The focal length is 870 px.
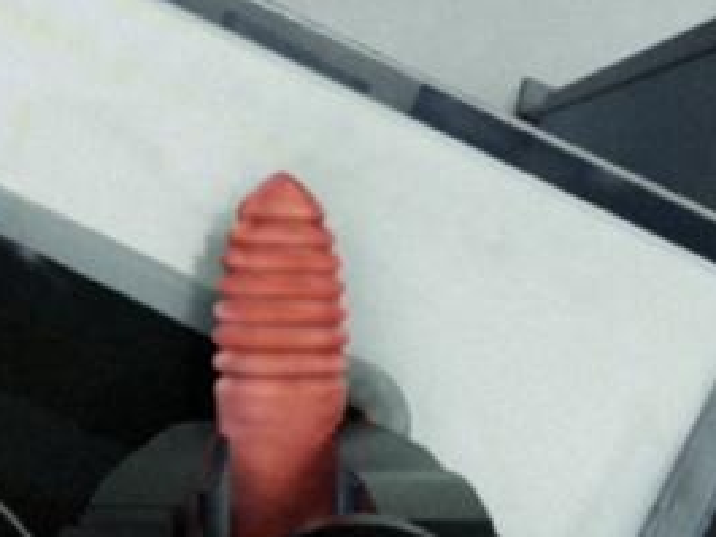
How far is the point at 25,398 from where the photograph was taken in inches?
6.39

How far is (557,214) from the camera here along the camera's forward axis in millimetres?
173

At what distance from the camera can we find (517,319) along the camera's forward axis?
0.569 feet

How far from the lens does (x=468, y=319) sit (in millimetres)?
173

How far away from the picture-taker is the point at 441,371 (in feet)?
0.57

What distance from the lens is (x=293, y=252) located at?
0.487ft

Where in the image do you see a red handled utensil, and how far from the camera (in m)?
(306,392), 0.146 m

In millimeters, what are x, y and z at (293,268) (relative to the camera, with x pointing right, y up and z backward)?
(-11, 0, -147)

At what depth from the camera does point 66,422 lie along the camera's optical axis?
0.536ft

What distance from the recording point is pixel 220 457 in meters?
0.14
